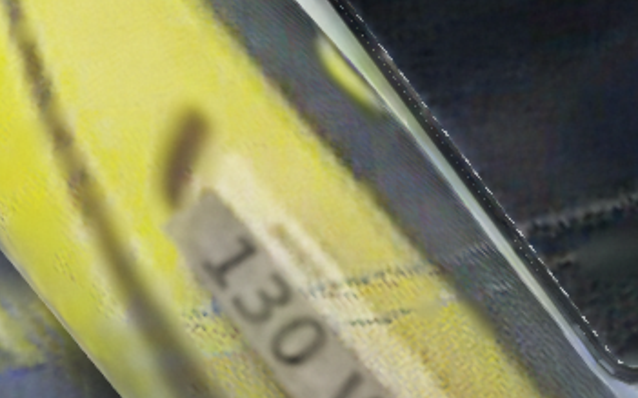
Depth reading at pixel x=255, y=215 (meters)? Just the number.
0.557
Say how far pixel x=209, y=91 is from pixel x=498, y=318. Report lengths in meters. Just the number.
0.052
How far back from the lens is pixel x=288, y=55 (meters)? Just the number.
0.569
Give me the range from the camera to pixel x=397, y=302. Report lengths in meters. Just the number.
0.554
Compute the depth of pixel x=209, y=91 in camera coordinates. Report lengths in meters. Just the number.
0.562
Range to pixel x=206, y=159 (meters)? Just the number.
0.559
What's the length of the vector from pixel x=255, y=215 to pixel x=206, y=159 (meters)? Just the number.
0.011
